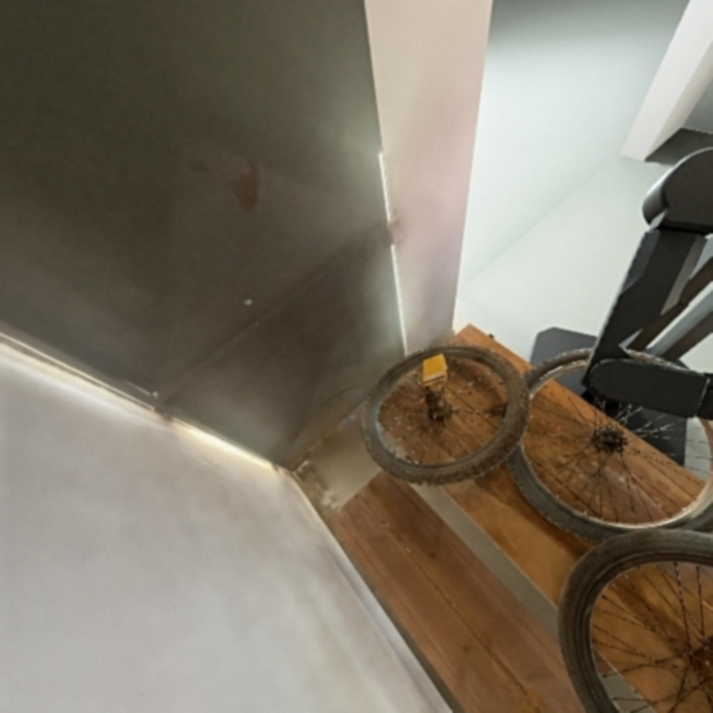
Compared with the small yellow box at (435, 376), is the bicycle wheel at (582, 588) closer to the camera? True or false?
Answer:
true
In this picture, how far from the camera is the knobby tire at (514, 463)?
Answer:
approx. 35.1 inches
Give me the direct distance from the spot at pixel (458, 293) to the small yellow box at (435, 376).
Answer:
approx. 52.6 inches
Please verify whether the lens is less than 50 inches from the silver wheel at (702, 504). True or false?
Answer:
true
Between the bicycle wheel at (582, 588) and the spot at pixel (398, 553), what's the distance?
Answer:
approx. 24.2 inches
